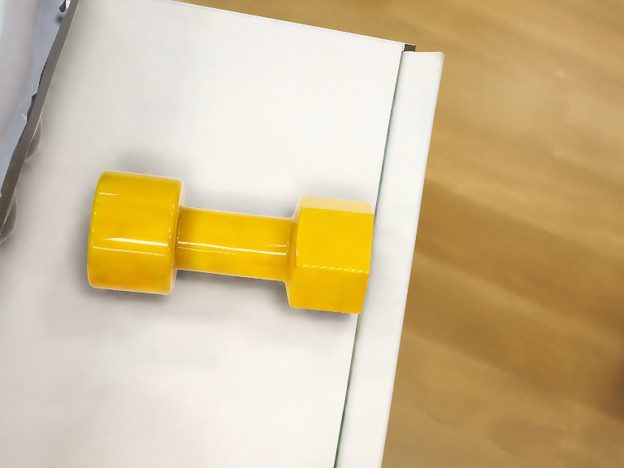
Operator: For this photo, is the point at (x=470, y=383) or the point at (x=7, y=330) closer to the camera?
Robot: That would be the point at (x=7, y=330).
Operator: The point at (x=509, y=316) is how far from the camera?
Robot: Roughly 43.4 centimetres from the viewpoint.
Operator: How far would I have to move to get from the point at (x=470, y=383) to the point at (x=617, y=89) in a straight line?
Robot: It comes to 12.4 centimetres.
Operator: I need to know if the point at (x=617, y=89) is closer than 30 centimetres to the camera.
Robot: no
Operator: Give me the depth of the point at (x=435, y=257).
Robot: Around 43.9 centimetres.
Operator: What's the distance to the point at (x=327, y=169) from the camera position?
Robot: Estimated at 32.7 centimetres.
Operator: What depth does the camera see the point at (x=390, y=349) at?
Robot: I'd estimate 31.4 centimetres.
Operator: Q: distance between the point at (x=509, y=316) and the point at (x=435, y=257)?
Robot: Best guess: 3.3 centimetres.
